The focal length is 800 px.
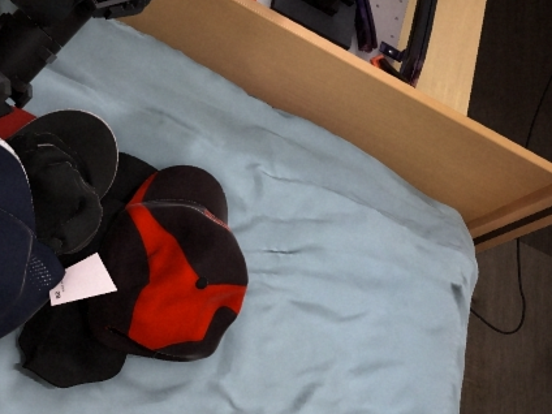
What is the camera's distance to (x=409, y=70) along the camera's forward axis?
1308mm

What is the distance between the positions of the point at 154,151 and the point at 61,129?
5.73 inches

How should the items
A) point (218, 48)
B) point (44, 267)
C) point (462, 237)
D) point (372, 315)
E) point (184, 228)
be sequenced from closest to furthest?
point (44, 267) → point (184, 228) → point (218, 48) → point (372, 315) → point (462, 237)

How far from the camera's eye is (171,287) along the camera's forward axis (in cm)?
87.5

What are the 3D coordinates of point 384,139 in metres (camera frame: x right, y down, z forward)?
(0.161, -0.099, 1.202)

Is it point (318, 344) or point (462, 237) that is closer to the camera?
point (318, 344)

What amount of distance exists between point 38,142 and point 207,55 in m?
0.301

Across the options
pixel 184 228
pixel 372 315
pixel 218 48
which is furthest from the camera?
pixel 372 315

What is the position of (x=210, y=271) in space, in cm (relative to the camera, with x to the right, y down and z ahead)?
(-7.4, 7.3, 89.8)

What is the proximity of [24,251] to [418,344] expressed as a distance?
2.018 feet

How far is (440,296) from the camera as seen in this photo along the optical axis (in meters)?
1.227

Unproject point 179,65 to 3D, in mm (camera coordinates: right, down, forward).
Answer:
(-133, -193, 1094)

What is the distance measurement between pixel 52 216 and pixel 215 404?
1.012ft

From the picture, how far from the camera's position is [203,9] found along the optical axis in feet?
3.349

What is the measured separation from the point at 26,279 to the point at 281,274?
14.65 inches

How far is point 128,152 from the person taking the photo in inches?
40.72

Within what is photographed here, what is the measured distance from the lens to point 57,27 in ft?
2.578

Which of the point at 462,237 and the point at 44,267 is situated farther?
the point at 462,237

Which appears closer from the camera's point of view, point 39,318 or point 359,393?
point 39,318

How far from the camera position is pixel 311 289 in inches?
43.59

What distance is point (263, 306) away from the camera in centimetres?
105.0

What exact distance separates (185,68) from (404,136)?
1.096 feet

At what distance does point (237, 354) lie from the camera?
1.011m
